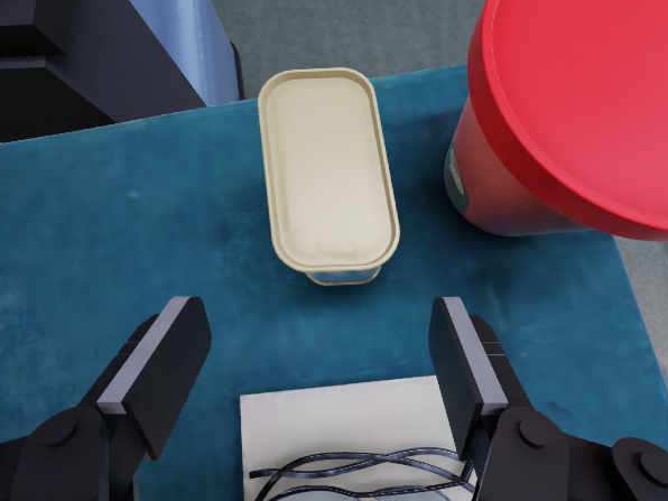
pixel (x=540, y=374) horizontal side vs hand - Right.
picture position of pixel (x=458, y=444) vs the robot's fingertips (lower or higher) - Lower.
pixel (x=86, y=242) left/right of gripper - Left.
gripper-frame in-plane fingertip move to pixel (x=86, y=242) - Left 16.2 cm, then down 3.5 cm.
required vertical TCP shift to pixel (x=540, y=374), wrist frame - Down 9.5 cm.
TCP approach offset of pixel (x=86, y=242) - 10.9 cm.
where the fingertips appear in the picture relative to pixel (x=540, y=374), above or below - Above.
